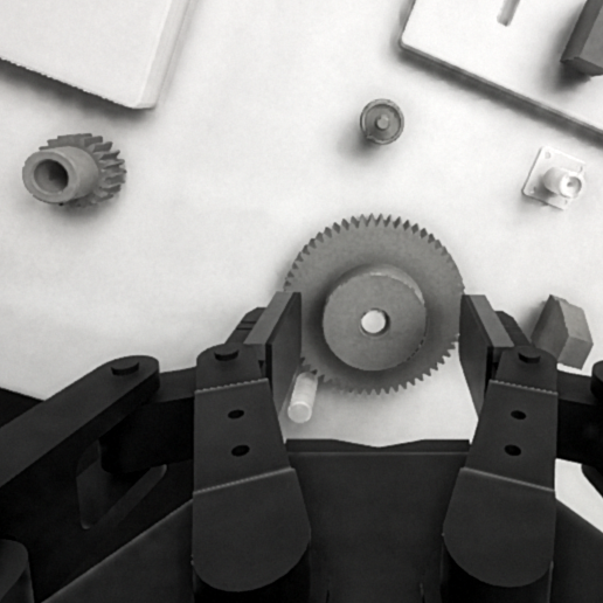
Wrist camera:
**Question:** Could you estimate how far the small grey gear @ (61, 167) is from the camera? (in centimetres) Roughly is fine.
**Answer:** 17

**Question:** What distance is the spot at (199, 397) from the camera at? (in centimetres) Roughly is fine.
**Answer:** 9

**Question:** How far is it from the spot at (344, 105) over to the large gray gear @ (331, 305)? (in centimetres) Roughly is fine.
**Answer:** 6

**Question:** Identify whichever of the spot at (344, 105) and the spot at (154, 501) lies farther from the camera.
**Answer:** spot at (154, 501)

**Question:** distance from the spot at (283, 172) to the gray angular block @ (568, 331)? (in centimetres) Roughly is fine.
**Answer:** 11

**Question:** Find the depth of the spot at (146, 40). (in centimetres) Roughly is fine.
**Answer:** 14

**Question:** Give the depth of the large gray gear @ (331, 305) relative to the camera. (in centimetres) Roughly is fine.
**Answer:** 16

